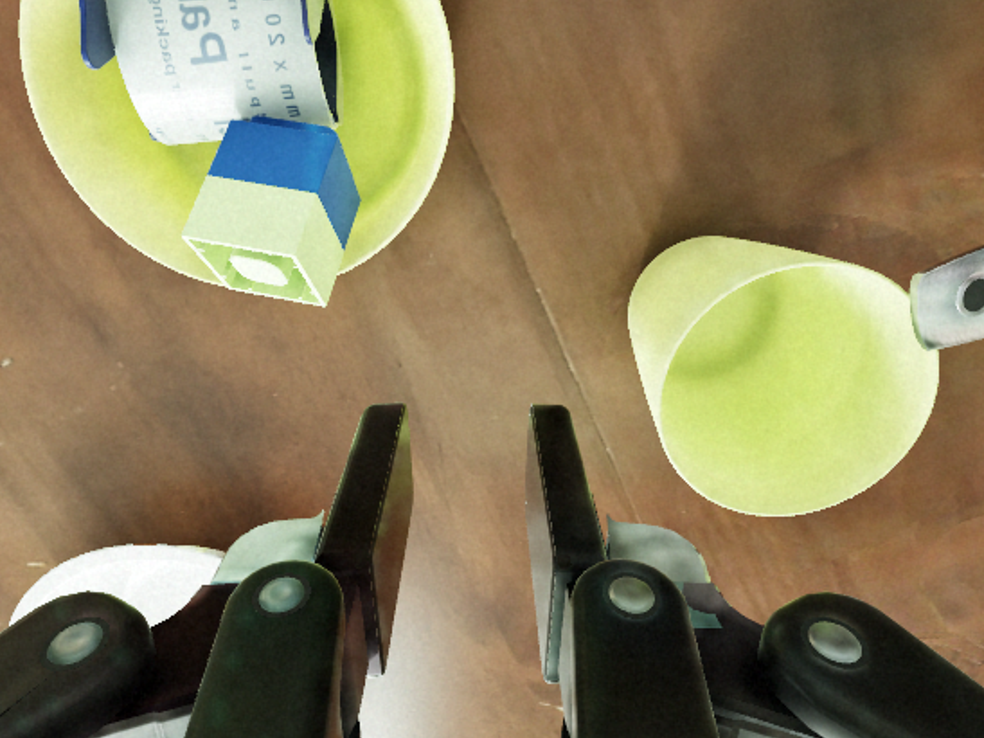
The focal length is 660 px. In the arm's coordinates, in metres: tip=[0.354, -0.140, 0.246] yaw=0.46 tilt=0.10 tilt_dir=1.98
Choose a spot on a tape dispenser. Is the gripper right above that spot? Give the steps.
Tape dispenser: at (243, 31)
Spot straight below the gripper: (474, 258)
Gap right in the image ≈ -0.061 m
Gap up in the image ≈ 0.074 m
Image right, in the arm's axes = (cos(yaw), sin(yaw)) = (cos(0.46), sin(0.46)) = (0.896, 0.444)
Image up, in the arm's axes = (-sin(yaw), cos(yaw)) = (-0.444, 0.896)
Move = gap right · image right + gap up · image up = -0.061 · (0.896, 0.444) + 0.074 · (-0.444, 0.896) = (-0.088, 0.039) m
Goal = tip + move = (0.354, -0.140) + (-0.088, 0.039) = (0.266, -0.101) m
Length of the move = √((-0.088)² + 0.039²) = 0.096 m
Lined up (within 0.02 m)? 0.096 ≥ 0.02, so no
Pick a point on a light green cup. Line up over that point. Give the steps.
Light green cup: at (747, 371)
Spot straight below the gripper: (474, 258)
Gap right in the image ≈ 0.104 m
Gap up in the image ≈ -0.042 m
Image right, in the arm's axes = (cos(yaw), sin(yaw)) = (cos(0.46), sin(0.46)) = (0.896, 0.444)
Image up, in the arm's axes = (-sin(yaw), cos(yaw)) = (-0.444, 0.896)
Move = gap right · image right + gap up · image up = 0.104 · (0.896, 0.444) + (-0.042) · (-0.444, 0.896) = (0.112, 0.009) m
Goal = tip + move = (0.354, -0.140) + (0.112, 0.009) = (0.466, -0.131) m
Length of the move = √(0.112² + 0.009²) = 0.112 m
Lined up before the move (within 0.02 m)? 0.112 ≥ 0.02, so no
